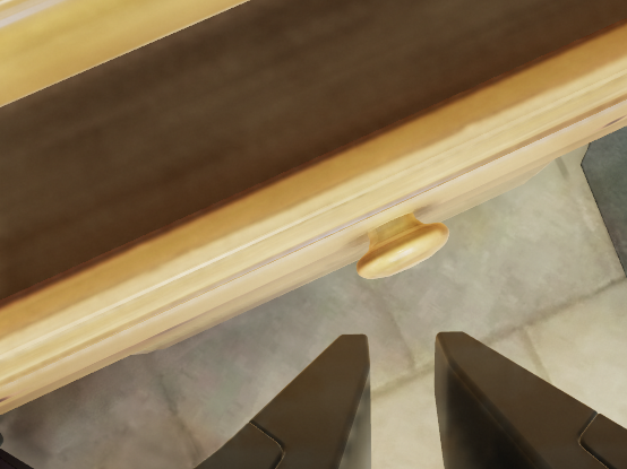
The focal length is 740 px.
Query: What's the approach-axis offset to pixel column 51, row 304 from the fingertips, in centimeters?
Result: 11.8 centimeters or so.
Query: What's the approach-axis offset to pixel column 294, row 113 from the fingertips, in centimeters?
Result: 27.3 centimeters or so.
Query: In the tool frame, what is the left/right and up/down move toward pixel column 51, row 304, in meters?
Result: Move 0.102 meters left and 0.042 meters down.
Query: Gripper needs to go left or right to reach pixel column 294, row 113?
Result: Looks like left.
